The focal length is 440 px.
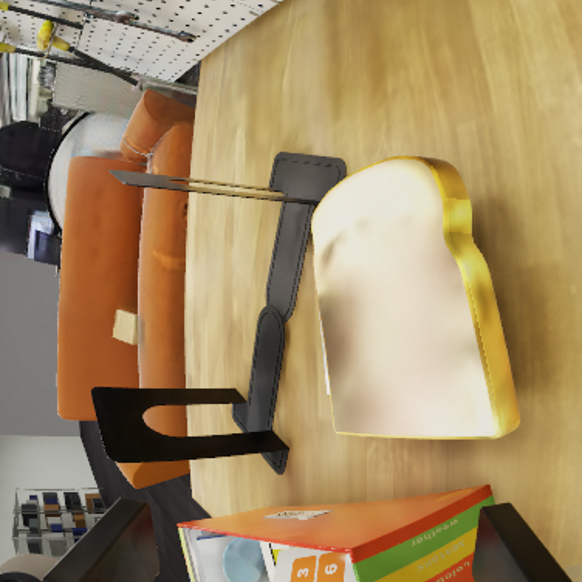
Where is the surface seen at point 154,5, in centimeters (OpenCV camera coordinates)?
(-18.2, -34.9, 45.3)

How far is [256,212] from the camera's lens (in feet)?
1.44

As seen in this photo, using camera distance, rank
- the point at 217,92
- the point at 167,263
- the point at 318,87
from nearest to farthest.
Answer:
the point at 318,87 < the point at 217,92 < the point at 167,263

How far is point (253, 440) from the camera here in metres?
0.37

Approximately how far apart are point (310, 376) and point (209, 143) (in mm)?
374

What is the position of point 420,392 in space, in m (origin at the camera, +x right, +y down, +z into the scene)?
(0.057, 0.047, 0.190)

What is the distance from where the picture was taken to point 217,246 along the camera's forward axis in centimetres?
52.6

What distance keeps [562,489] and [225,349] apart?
38.6 centimetres

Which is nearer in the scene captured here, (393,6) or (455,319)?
(455,319)

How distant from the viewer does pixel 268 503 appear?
0.41 m

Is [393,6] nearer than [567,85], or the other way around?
[567,85]

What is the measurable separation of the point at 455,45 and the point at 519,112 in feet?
0.22

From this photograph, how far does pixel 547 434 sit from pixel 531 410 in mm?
14

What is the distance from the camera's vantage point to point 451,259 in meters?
0.17

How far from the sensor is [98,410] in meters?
0.35

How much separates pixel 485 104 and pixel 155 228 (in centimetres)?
183.8

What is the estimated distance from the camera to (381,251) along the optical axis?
20.3cm

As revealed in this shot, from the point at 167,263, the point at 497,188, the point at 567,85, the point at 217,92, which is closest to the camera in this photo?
the point at 567,85

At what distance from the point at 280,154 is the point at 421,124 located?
6.85 inches

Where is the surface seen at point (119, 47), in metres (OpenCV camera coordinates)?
(-0.294, -0.389, 0.613)

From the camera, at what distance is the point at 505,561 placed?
67 millimetres

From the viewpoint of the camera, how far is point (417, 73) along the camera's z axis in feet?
0.82
